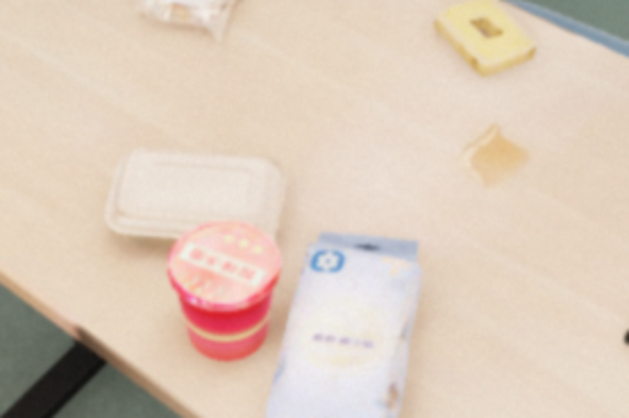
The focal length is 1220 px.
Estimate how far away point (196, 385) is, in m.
1.212
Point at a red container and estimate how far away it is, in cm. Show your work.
Pixel: (214, 335)
Endpoints: (186, 330), (267, 324)
Size in pixels = √((267 − 186)² + (330 − 324)²) = 81 px
Actual size ≈ 8.0 cm
Distance = focal length × actual size / size in pixels = 1220 × 8.0 / 81 = 120.5 cm
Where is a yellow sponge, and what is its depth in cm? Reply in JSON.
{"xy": [500, 44], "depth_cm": 143.2}
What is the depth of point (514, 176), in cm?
133.8
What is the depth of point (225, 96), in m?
1.449
